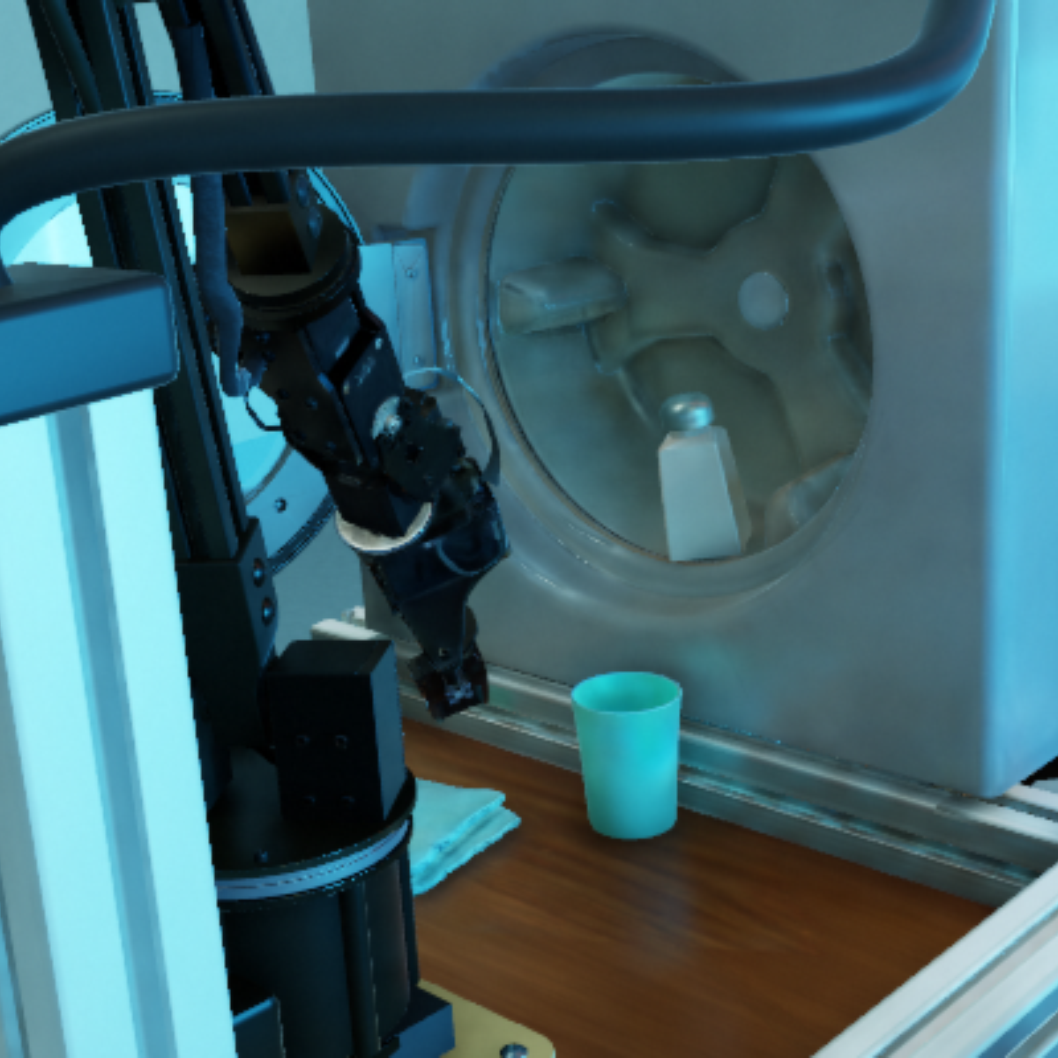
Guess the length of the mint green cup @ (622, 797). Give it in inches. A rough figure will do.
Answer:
roughly 3 inches
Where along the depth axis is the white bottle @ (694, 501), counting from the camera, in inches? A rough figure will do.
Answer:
roughly 34 inches
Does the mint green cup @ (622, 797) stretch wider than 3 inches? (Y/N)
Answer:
N
